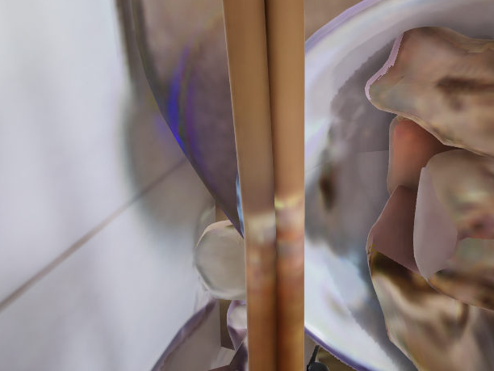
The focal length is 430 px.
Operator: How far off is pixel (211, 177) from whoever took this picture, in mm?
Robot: 209 millimeters.
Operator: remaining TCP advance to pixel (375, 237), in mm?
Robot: 49 millimeters.
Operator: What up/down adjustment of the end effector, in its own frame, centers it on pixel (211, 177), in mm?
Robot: 11 millimeters down.
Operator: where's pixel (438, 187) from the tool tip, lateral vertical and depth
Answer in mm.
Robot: 44 millimeters right, then 30 millimeters up, then 34 millimeters forward.
